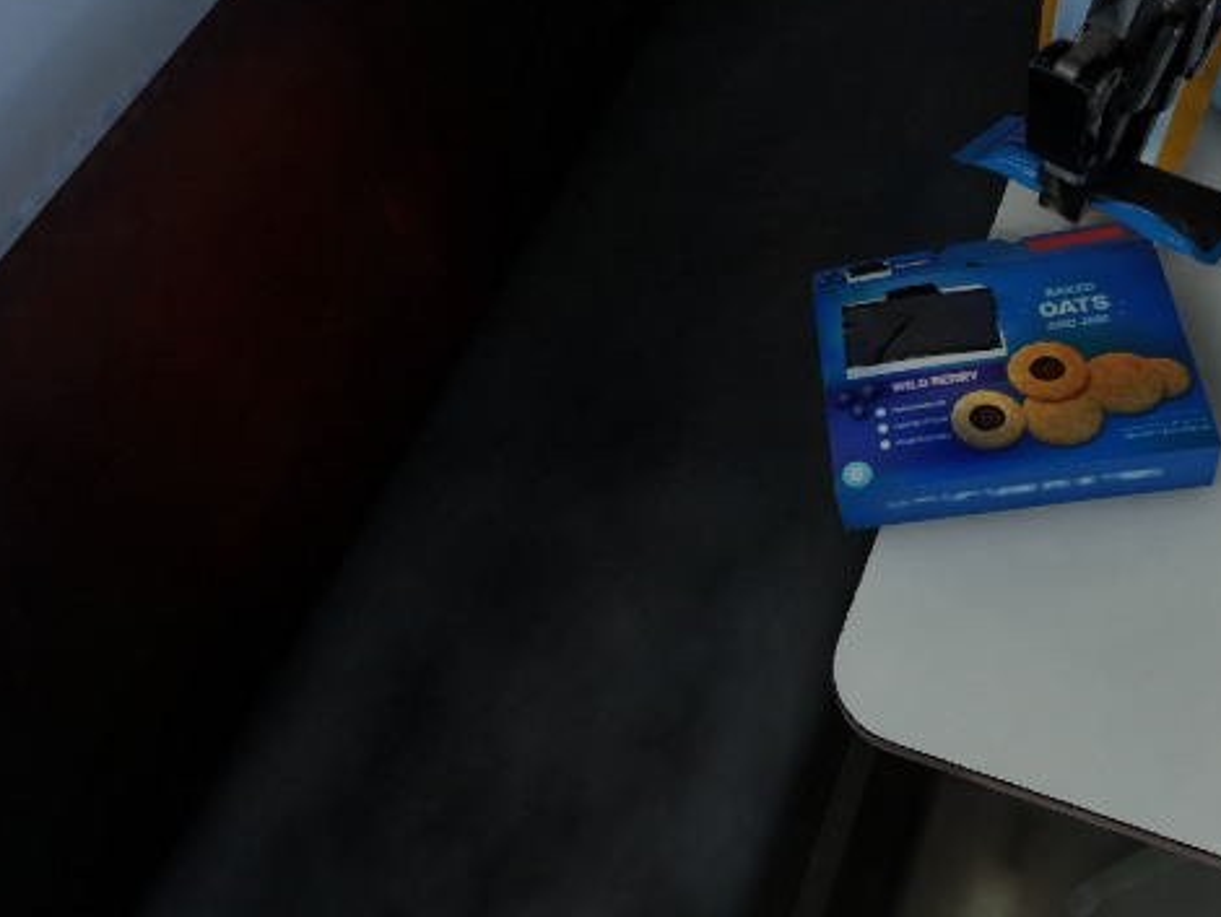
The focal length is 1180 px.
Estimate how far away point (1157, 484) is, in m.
0.63
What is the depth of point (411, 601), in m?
1.02
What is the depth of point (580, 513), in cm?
102.5
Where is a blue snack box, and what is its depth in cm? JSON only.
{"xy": [1037, 344], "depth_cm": 66.0}
